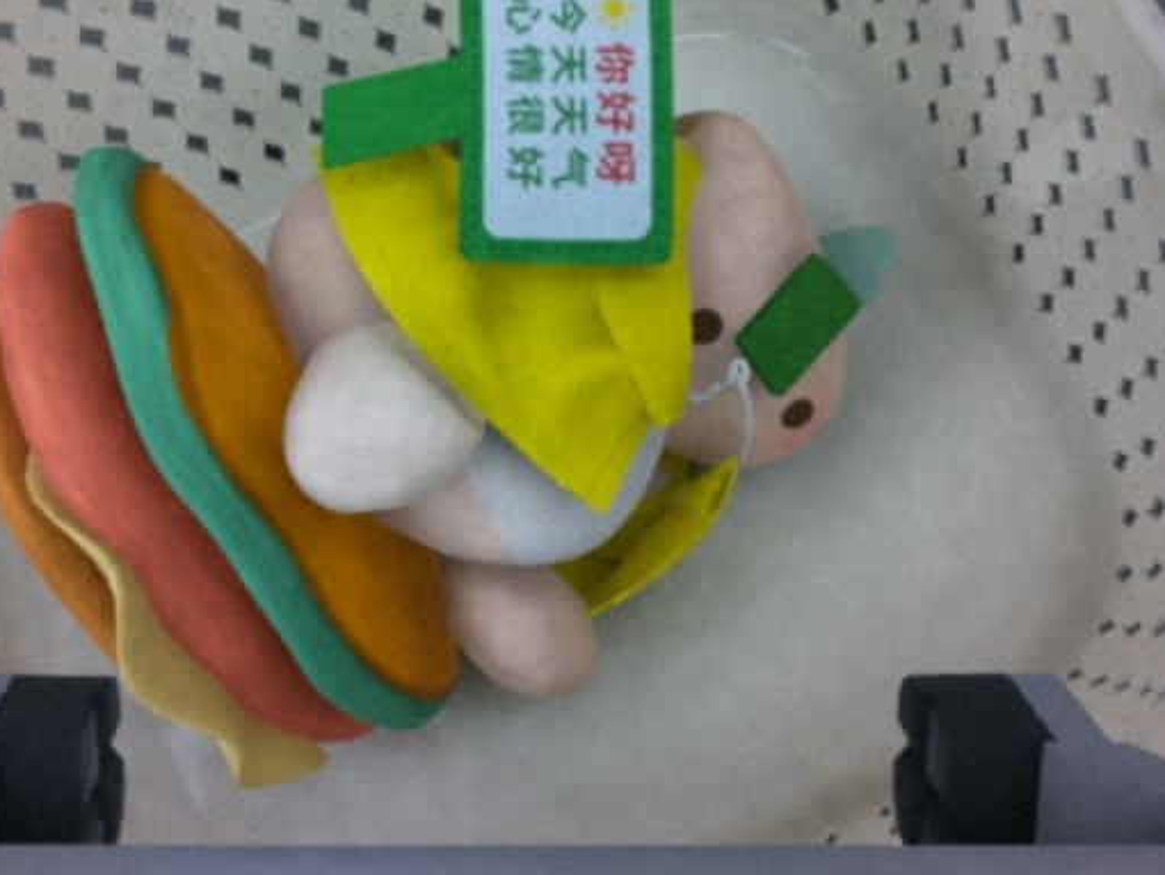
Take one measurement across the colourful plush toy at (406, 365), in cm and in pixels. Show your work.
True span ≈ 14.6 cm
Endpoints: (71, 614), (740, 118)
Span in the image = sqrt((740 - 71)^2 + (614 - 118)^2) = 833 px
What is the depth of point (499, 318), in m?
0.279
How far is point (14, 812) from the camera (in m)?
0.150
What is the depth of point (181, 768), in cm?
38.1
